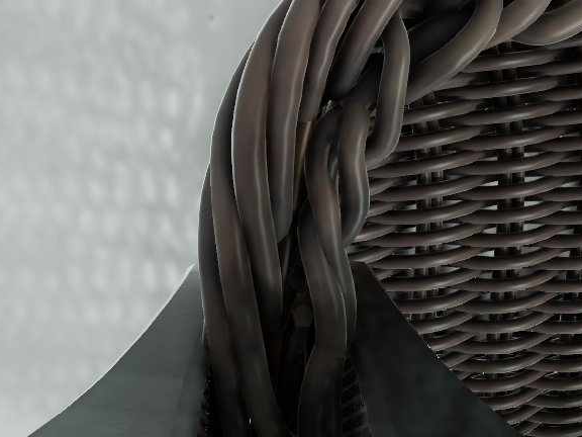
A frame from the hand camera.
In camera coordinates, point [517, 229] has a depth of 20 cm.
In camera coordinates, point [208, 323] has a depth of 9 cm.
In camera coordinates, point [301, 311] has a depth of 9 cm.
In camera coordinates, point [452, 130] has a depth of 19 cm.
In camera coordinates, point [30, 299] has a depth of 19 cm.
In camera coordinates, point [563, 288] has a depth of 21 cm.
